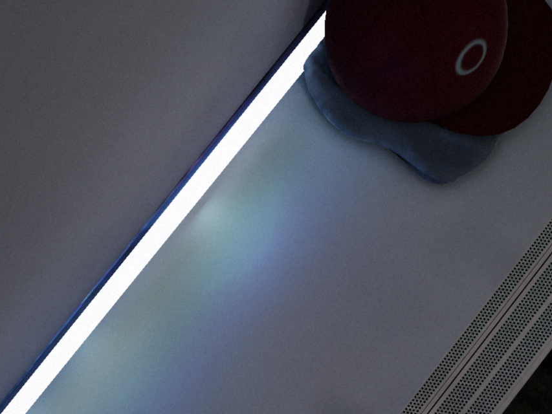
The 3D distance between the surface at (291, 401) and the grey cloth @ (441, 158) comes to 33.7 cm.
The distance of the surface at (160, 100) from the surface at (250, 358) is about 34.2 cm.
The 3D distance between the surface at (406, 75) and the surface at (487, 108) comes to 13.7 cm.
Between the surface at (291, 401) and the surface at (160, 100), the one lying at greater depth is the surface at (291, 401).
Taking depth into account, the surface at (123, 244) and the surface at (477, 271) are 41.8 cm apart.
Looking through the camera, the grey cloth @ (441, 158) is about 91.3 cm away.
